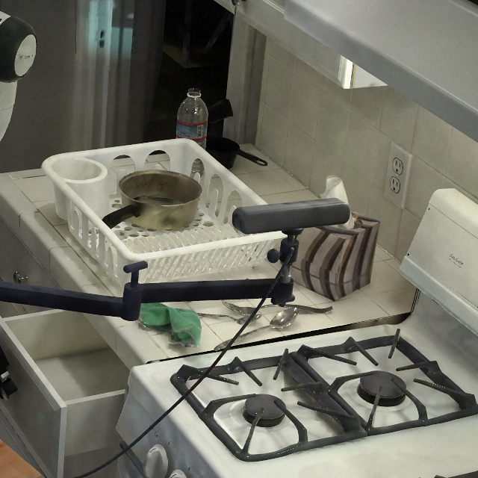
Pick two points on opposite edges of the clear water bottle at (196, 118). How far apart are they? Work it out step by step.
Real size ≈ 6.3 cm
Opposite edges: (177, 117), (207, 119)
Apparent size = √((207 − 177)² + (119 − 117)²) = 30 px
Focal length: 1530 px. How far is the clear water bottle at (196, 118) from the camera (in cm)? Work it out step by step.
Depth = focal length × real size / apparent size = 1530 × 6.3 / 30 = 321.3 cm
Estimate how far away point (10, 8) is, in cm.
409.2
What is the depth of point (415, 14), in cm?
216.6
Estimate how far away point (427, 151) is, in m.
2.84
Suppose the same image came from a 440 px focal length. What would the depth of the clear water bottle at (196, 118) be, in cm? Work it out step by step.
Depth = focal length × real size / apparent size = 440 × 6.3 / 30 = 92.4 cm
